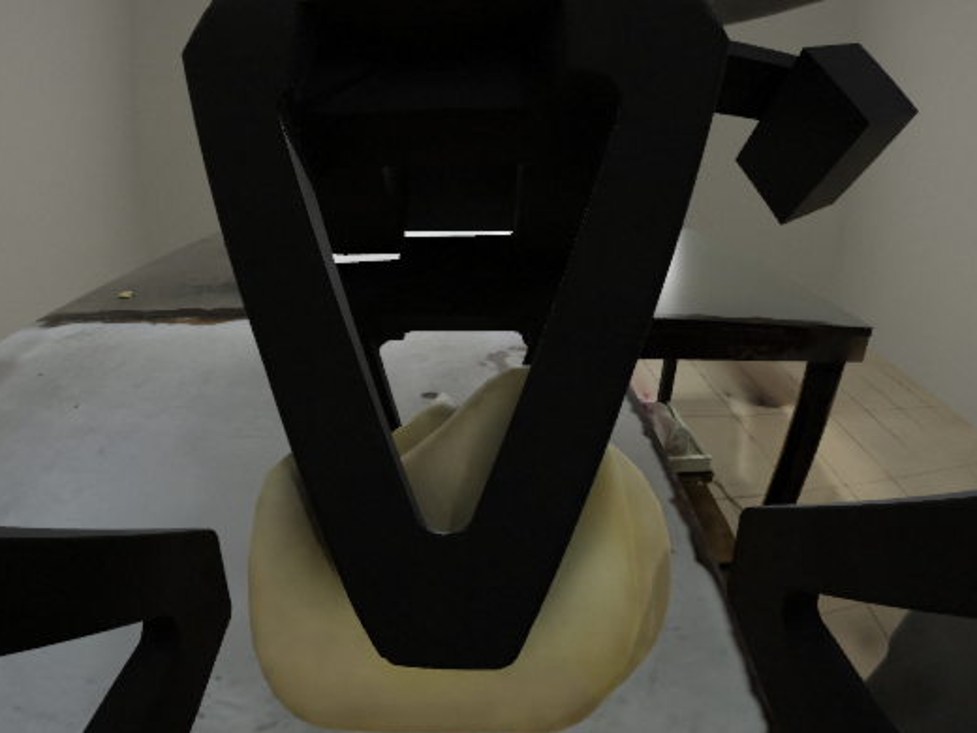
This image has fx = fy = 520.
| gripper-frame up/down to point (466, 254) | 5cm up |
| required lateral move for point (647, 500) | right |
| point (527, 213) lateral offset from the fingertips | 1cm to the right |
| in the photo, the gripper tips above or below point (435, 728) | above |
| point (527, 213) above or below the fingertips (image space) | above |
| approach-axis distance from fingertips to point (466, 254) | 6cm |
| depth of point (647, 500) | 7cm |
